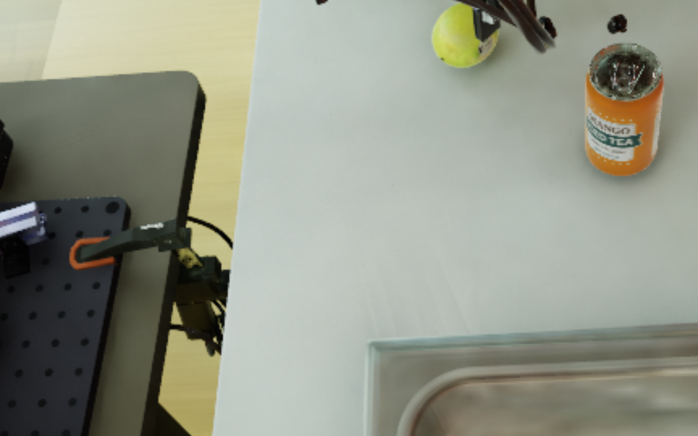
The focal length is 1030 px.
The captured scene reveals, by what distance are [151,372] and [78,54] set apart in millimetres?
1494

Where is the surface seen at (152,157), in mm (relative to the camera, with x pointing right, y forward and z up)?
(-180, 959, 56)

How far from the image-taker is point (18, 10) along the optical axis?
2.307 m

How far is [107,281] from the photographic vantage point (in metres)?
0.885

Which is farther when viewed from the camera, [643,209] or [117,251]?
[117,251]

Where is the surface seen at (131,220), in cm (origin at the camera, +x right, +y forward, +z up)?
(-19.2, 92.8, -0.2)

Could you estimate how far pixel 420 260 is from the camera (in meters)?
0.809

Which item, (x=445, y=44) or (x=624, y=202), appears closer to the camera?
(x=624, y=202)

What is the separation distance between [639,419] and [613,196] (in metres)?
0.174

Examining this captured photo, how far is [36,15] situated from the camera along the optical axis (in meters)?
2.289

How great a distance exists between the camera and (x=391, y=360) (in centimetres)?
77.0

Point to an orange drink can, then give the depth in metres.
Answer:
[626,142], 0.765 metres

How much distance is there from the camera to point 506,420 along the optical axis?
0.812 meters

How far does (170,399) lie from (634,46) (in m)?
1.212

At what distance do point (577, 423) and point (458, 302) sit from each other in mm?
138

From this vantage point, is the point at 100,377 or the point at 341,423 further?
the point at 100,377

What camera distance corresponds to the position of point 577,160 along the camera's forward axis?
82.7 cm

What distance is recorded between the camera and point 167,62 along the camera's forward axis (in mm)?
2147
